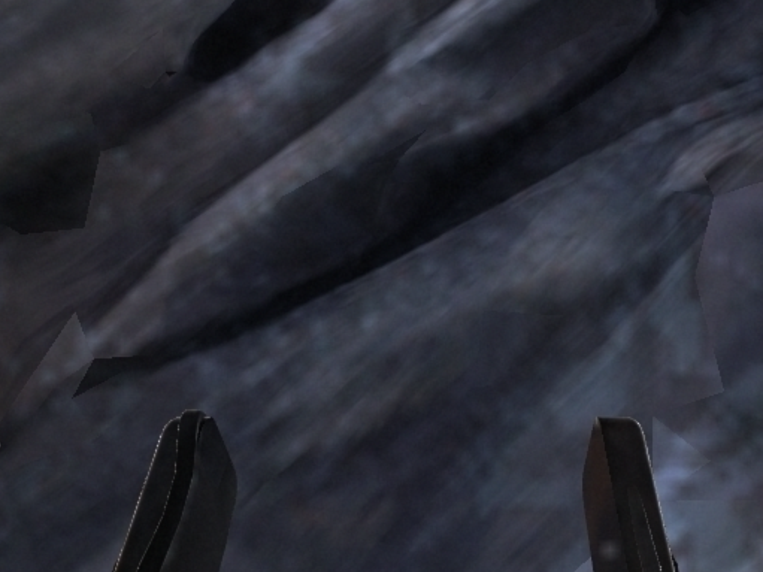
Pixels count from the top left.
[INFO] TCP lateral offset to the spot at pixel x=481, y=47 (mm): right by 15
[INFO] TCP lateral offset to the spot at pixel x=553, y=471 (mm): right by 34
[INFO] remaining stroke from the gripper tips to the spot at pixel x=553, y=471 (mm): 40
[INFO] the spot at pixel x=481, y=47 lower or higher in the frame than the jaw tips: higher
